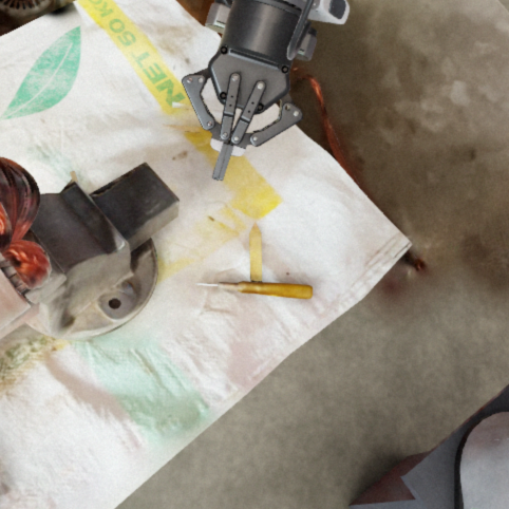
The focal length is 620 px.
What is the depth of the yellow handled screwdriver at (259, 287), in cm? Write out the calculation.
Actual size ~ 13.2 cm
Edges: (195, 283), (312, 292)
Apparent size = sqrt((312 - 195)**2 + (292 - 283)**2) = 117 px
Distance from the camera = focal length * actual size / apparent size = 620 * 13.2 / 117 = 69.9 cm
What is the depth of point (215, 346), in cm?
66.8
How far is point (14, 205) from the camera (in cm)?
46.0
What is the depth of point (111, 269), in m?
0.624
